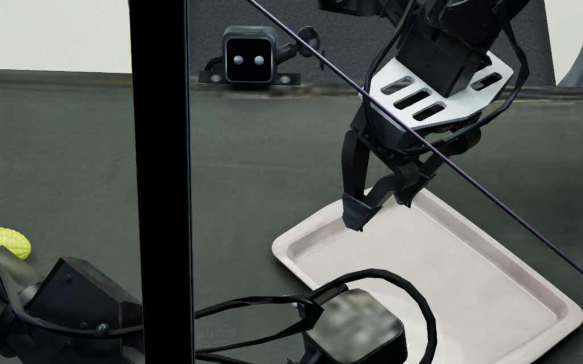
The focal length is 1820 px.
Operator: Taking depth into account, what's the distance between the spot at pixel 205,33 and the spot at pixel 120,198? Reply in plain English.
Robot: Somewhere around 0.8m.
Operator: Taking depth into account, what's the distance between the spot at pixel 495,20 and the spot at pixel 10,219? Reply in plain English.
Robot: Somewhere around 0.5m.
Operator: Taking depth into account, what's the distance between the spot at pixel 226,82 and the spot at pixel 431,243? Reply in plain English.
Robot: Somewhere around 0.3m.
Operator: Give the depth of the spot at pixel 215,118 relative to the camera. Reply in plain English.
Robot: Roughly 1.6m from the viewpoint.
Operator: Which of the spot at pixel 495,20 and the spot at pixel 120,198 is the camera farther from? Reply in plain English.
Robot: My answer is the spot at pixel 120,198.
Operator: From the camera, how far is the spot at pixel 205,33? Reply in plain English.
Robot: It's about 2.2m away.
